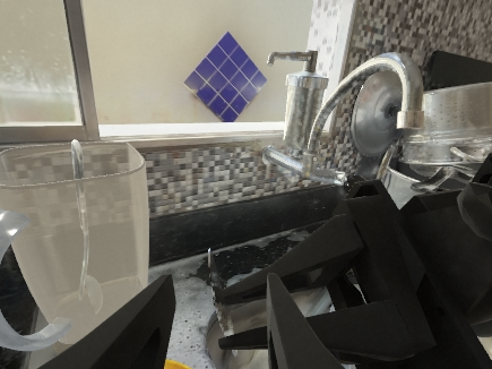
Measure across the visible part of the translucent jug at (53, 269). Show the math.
Physical size ≈ 24.5 cm
Endpoints: (53, 145), (53, 347)
Size in the image = 347 - 145 = 202 px
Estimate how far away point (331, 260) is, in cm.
12.7
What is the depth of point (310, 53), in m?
0.446
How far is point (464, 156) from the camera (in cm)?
53.3
